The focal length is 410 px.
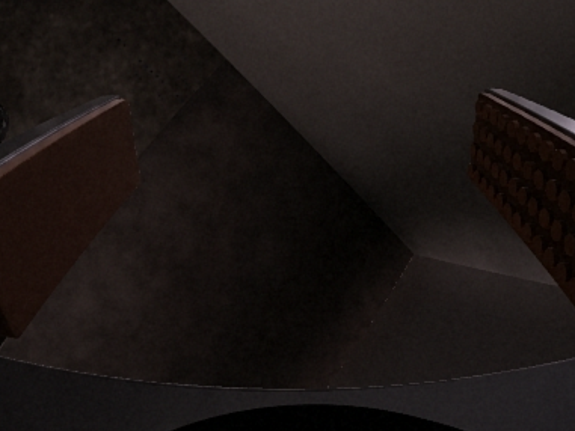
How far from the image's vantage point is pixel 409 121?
1.191 m

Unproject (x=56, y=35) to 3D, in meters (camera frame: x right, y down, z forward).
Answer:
(-0.857, -0.643, 1.257)

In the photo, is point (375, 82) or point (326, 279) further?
point (326, 279)

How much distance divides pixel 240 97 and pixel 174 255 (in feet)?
2.255

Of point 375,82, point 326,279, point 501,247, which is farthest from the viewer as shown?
point 326,279

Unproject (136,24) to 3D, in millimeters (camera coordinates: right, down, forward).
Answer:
(-585, -717, 1393)

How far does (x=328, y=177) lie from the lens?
186.9 cm

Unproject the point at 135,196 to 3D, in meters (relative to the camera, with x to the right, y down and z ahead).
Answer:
(-0.571, -0.065, 1.480)

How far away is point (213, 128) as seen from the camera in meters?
1.595

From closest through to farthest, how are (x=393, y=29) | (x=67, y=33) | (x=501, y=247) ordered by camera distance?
(x=393, y=29) → (x=67, y=33) → (x=501, y=247)

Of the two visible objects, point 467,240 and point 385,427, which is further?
point 467,240

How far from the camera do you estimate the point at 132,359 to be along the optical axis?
1.528 metres

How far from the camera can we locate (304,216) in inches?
72.09

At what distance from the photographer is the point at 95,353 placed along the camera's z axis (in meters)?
1.456

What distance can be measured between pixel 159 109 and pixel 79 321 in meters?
0.869

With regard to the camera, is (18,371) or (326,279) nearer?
(18,371)

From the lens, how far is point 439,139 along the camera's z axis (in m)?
1.168

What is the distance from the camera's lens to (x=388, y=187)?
1.682 meters

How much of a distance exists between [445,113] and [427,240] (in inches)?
38.01

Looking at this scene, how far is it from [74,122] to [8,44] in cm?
159.2

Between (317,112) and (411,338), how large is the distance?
1.125 metres

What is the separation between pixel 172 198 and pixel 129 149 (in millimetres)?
1521

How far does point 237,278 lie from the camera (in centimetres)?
171.2
